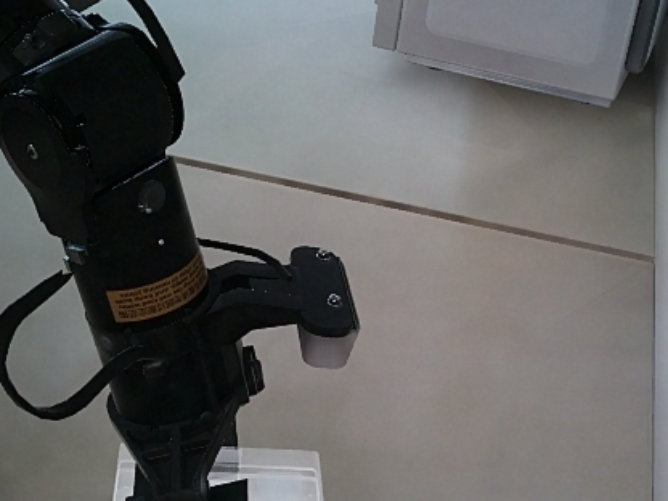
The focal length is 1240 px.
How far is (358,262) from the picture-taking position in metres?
1.024

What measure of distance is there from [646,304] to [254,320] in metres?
0.543

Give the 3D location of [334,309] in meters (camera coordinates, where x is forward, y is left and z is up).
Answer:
(0.570, 0.000, -0.027)

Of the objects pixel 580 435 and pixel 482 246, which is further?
pixel 482 246

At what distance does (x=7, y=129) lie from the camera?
1.698 feet

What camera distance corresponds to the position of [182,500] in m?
0.528

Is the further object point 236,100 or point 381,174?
point 236,100

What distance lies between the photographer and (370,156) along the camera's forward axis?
4.006ft

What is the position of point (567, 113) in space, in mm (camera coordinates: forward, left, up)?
(1417, -267, 157)

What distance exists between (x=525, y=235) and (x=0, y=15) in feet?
2.220

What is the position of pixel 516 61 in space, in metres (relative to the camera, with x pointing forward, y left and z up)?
(1.423, -0.209, 0.216)

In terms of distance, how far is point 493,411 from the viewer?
2.770 feet

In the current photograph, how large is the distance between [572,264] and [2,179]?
0.497 metres

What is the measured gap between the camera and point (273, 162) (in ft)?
3.858

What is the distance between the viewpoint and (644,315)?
100.0 cm

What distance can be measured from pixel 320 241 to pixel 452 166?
230 mm

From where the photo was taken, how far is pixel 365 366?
877mm

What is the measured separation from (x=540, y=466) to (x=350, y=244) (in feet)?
1.046

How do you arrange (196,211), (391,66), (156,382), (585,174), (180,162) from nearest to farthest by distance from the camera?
1. (156,382)
2. (196,211)
3. (180,162)
4. (585,174)
5. (391,66)

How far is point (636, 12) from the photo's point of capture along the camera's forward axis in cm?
137.0

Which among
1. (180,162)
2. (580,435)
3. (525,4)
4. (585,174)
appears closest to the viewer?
(580,435)

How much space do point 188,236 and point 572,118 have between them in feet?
3.039

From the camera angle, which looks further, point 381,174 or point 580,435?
point 381,174
